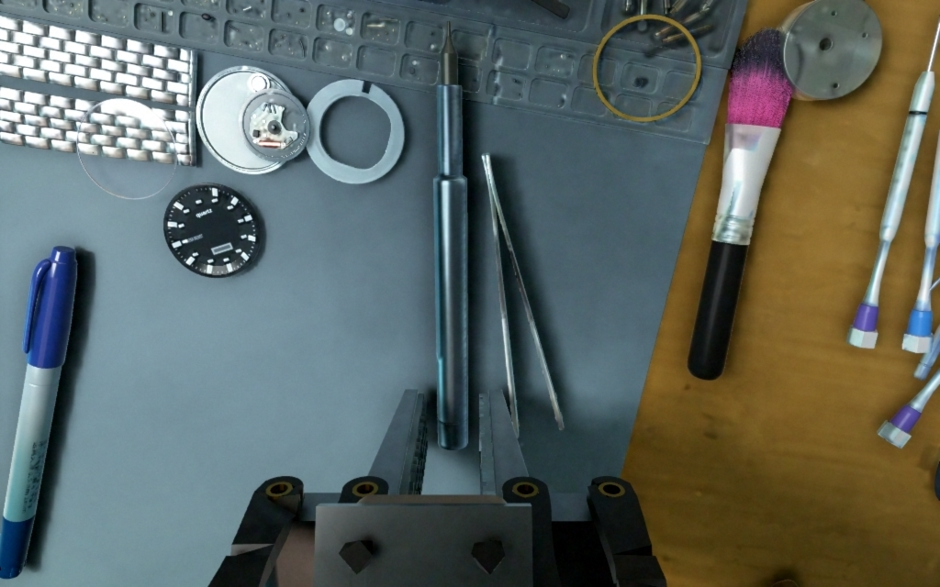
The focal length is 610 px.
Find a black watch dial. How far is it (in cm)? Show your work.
Location: (221, 238)
Edge pixels: (163, 230), (261, 230)
Span in pixels = 261 - 163 = 98 px
Physical span ≈ 3.3 cm
Depth = focal length × physical span / span in pixels = 610 × 3.3 / 98 = 20.5 cm
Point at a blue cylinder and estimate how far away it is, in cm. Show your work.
Location: (50, 339)
Edge pixels: (41, 368), (58, 245)
Span in pixels = √((58 - 41)² + (368 - 245)²) = 124 px
Physical span ≈ 4.3 cm
Depth = focal length × physical span / span in pixels = 610 × 4.3 / 124 = 21.2 cm
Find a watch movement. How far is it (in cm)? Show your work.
Location: (285, 135)
Edge pixels: (274, 88), (274, 162)
Span in pixels = 162 - 88 = 74 px
Physical span ≈ 2.3 cm
Depth = focal length × physical span / span in pixels = 610 × 2.3 / 74 = 19.0 cm
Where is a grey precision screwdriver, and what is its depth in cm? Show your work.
Location: (456, 304)
Edge pixels: (449, 21), (451, 450)
Span in pixels = √((451 - 449)² + (450 - 21)²) = 429 px
Physical span ≈ 14.0 cm
Depth = focal length × physical span / span in pixels = 610 × 14.0 / 429 = 19.9 cm
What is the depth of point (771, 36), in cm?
18.3
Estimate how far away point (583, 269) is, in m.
0.21
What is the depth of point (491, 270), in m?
0.21
